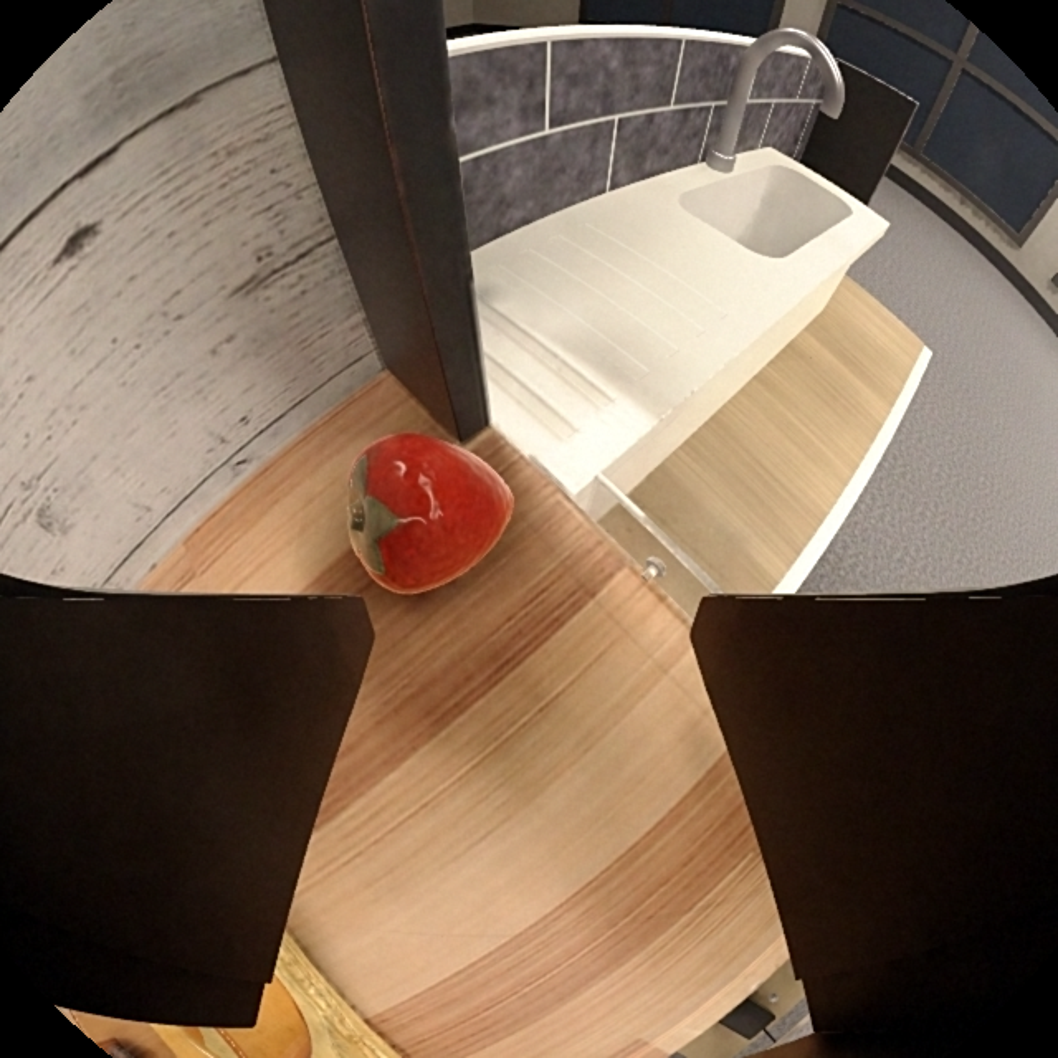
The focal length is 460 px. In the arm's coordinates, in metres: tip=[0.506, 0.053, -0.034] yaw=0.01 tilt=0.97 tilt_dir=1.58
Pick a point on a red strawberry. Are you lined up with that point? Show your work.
Red strawberry: at (414, 548)
Where the gripper would land if it went straight down: (531, 643)
Offset right in the image ≈ -0.026 m
Offset up in the image ≈ 0.016 m
Image right, in the arm's axes = (cos(yaw), sin(yaw)) = (cos(0.01), sin(0.01)) = (1.000, 0.010)
Image up, in the arm's axes = (-sin(yaw), cos(yaw)) = (-0.010, 1.000)
Move = offset right × image right + offset up × image up = -0.026 × (1.000, 0.010) + 0.016 × (-0.010, 1.000) = (-0.026, 0.016) m
New position = tip + move = (0.506, 0.053) + (-0.026, 0.016) = (0.480, 0.069) m
Length of the move = √((-0.026)² + 0.016²) = 0.031 m
Lined up (within 0.02 m)? 0.031 ≥ 0.02, so no
